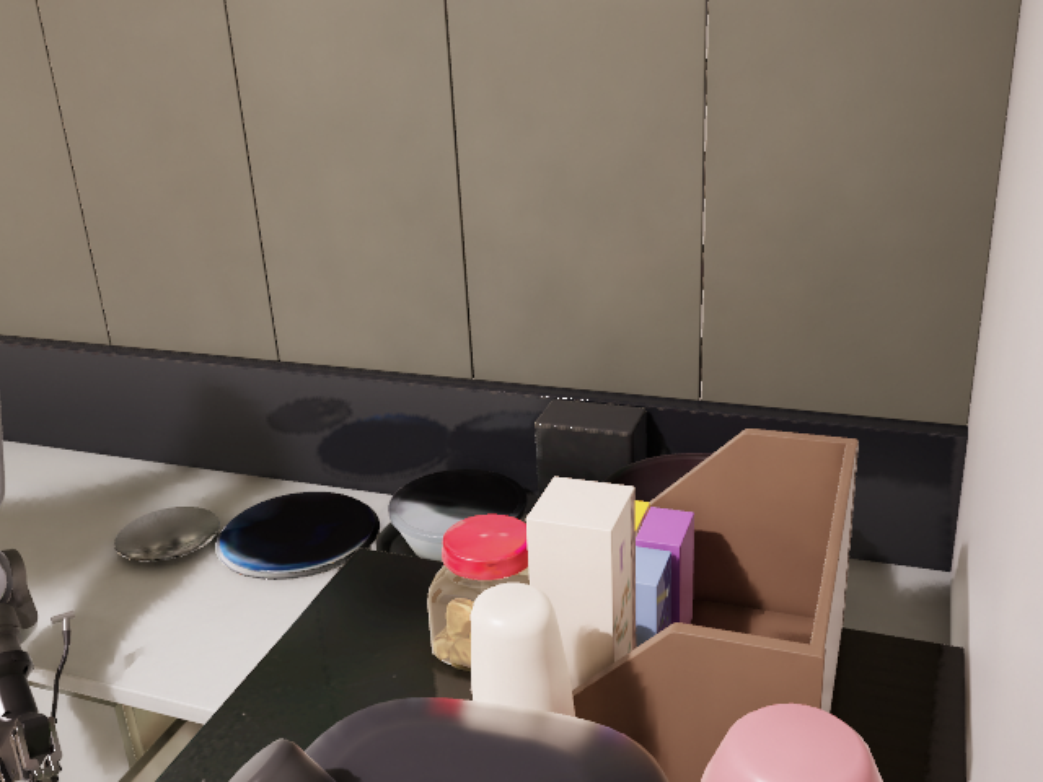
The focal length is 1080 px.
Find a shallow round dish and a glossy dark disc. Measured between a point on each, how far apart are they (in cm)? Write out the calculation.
Shallow round dish: at (168, 535), depth ≈ 145.6 cm
Glossy dark disc: at (246, 543), depth ≈ 143.1 cm
Difference in the image plane ≈ 11.1 cm
Depth difference = 145.6 − 143.1 = 2.5 cm
Distance = √(difference in the image plane² + depth difference²) = √(11.1² + 2.5²) = 11.4 cm
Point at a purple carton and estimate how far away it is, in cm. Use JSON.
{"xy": [660, 528], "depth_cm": 95.5}
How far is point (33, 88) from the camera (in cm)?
151.9
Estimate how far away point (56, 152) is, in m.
1.549
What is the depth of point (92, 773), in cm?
128.9
